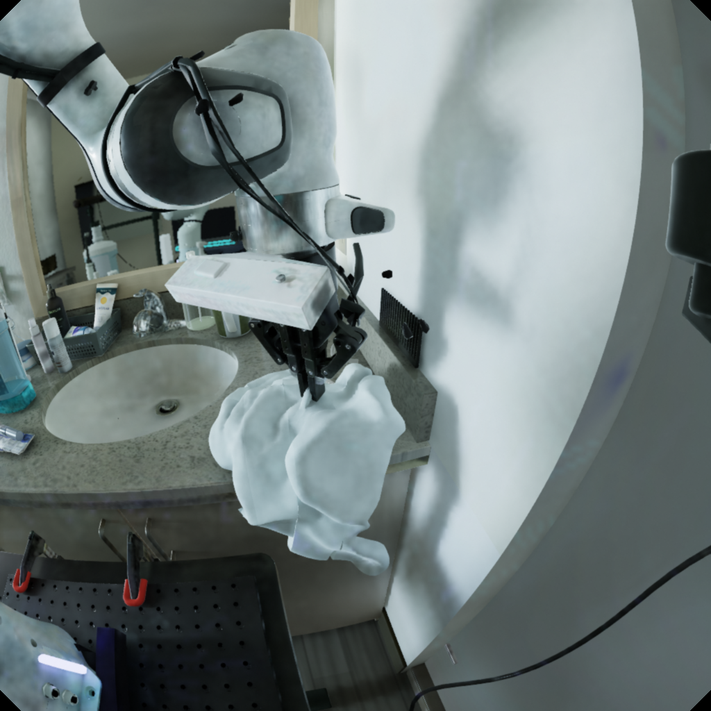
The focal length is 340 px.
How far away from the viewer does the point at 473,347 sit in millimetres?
295

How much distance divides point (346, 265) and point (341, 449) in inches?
20.20

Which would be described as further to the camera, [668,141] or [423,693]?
[423,693]

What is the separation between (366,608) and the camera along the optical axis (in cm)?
73.8

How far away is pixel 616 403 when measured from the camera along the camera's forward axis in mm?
193

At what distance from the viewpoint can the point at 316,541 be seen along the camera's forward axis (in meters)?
0.34

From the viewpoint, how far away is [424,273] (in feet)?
1.22

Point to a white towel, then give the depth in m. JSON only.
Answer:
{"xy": [305, 444], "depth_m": 0.282}

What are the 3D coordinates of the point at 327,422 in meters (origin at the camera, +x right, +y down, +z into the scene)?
(-0.025, 0.060, 0.297)

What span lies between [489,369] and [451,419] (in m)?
0.10

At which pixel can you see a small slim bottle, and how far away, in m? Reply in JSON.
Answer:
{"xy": [41, 350], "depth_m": 0.514}

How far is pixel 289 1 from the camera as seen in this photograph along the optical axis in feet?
1.54

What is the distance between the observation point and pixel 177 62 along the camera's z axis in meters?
0.11

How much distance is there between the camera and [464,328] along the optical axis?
1.008ft

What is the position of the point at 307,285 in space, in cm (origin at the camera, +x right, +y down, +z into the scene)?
(-2.8, -4.2, 19.4)

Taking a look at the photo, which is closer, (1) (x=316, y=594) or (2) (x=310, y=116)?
(2) (x=310, y=116)

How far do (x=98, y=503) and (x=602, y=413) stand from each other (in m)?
0.54

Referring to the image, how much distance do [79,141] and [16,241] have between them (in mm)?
757

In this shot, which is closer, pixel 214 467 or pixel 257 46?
pixel 257 46

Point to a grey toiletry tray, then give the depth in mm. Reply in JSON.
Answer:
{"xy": [109, 339], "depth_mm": 647}
